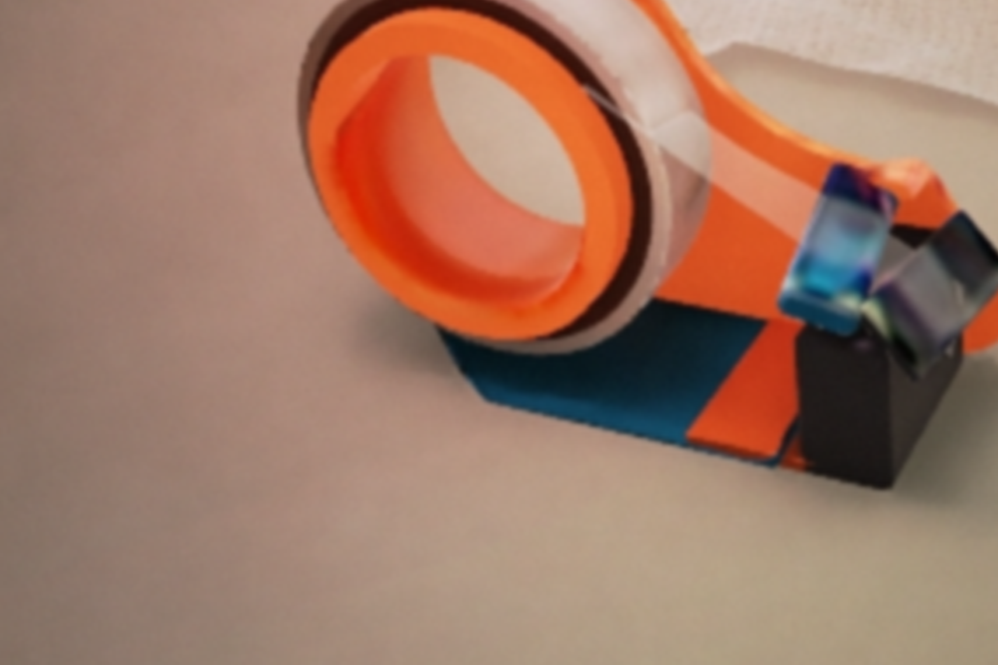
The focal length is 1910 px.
For a two-finger grasp, how wide is the orange tape dispenser?

8.7 centimeters

Find the distance between the orange tape dispenser and the camera.

45.0 centimeters

Along its longest axis, how long is the orange tape dispenser?

15.6 centimeters

